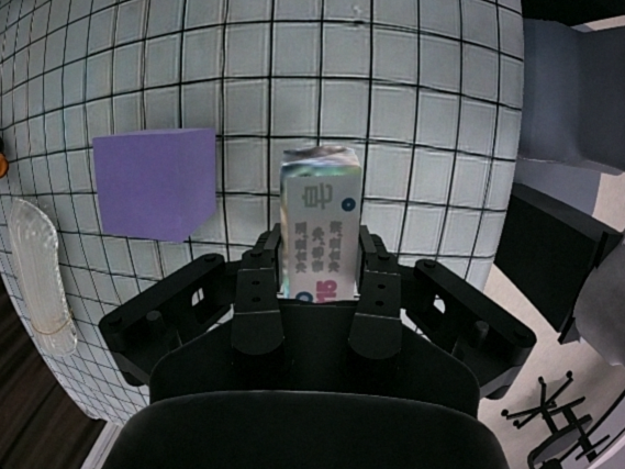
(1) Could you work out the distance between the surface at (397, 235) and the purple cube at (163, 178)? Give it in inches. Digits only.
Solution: 7.2
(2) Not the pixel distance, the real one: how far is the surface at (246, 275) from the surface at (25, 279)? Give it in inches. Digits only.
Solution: 13.6
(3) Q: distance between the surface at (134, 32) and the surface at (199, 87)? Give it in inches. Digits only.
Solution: 3.6
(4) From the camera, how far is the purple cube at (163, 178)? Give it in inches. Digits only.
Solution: 6.1
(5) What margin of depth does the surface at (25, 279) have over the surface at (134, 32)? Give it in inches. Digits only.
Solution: 1.8
